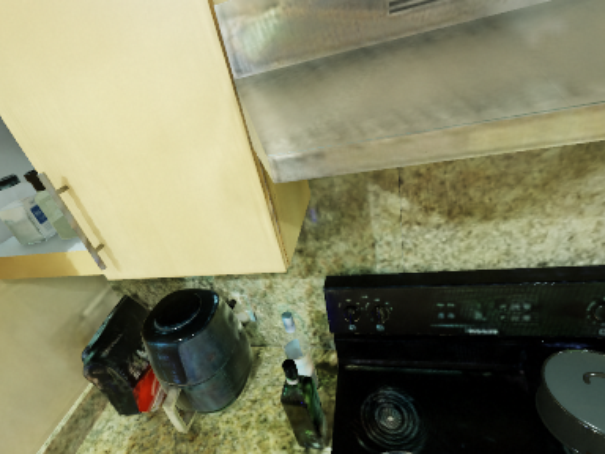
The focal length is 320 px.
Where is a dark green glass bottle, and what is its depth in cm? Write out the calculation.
Pixel: (303, 416)
Edges: (287, 419), (322, 408)
Span in pixels = √((322 - 287)² + (419 - 408)²) = 37 px
Physical span ≈ 9.7 cm
Distance = focal length × physical span / span in pixels = 320 × 9.7 / 37 = 83.9 cm
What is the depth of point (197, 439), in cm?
93.9
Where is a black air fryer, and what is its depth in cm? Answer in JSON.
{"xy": [175, 341], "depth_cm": 85.4}
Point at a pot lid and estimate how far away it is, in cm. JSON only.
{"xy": [575, 387], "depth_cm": 66.6}
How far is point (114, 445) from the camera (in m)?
0.98
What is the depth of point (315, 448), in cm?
83.4
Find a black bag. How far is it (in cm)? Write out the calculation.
Pixel: (123, 379)
Edges: (112, 309), (121, 414)
Span in pixels = √((121 - 112)² + (414 - 309)²) = 105 px
Physical span ≈ 35.7 cm
Distance = focal length × physical span / span in pixels = 320 × 35.7 / 105 = 108.8 cm
